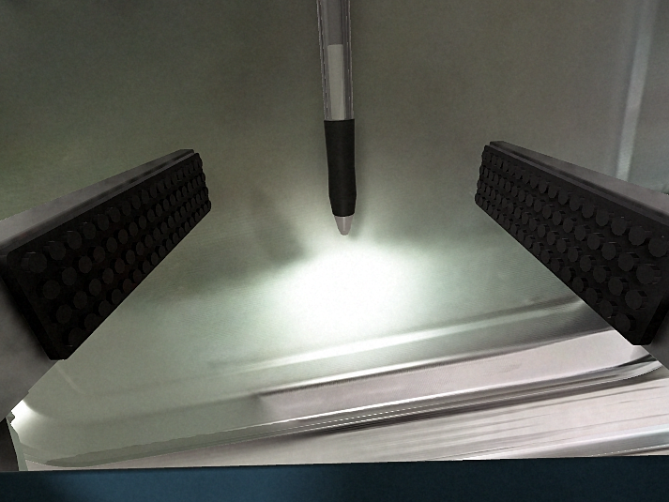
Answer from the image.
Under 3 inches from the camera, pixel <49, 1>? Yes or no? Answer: No
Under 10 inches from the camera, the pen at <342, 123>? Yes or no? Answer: Yes
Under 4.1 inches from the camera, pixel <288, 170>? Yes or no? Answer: No
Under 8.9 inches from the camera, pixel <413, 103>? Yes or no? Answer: Yes
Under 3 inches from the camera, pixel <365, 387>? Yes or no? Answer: No
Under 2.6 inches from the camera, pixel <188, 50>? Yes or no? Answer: No
